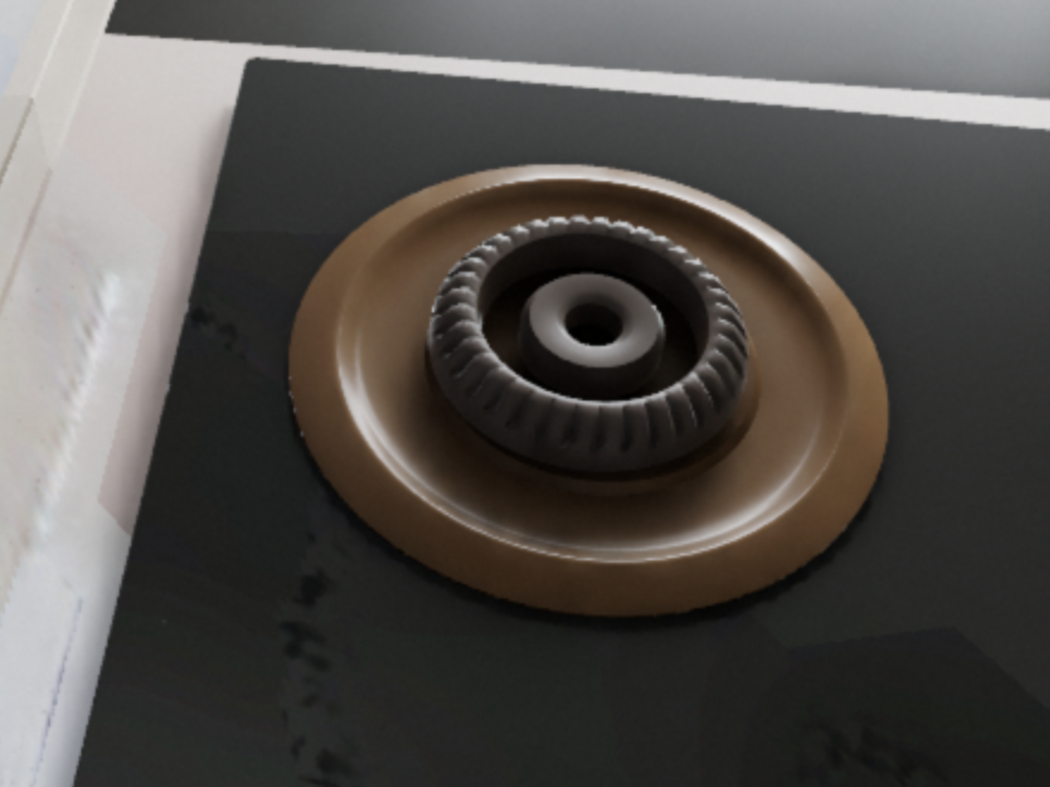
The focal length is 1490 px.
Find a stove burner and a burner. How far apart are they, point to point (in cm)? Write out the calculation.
Stove burner: pixel (752, 516), depth ≈ 51.7 cm
Burner: pixel (492, 385), depth ≈ 51.5 cm
Offset in the image plane ≈ 10.1 cm
Depth offset = 51.7 - 51.5 = 0.2 cm
Total distance = sqrt(offset in the image plane^2 + depth offset^2) = sqrt(10.1^2 + 0.2^2) = 10.1 cm
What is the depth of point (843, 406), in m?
0.555
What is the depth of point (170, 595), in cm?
46.6
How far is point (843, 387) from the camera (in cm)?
56.2
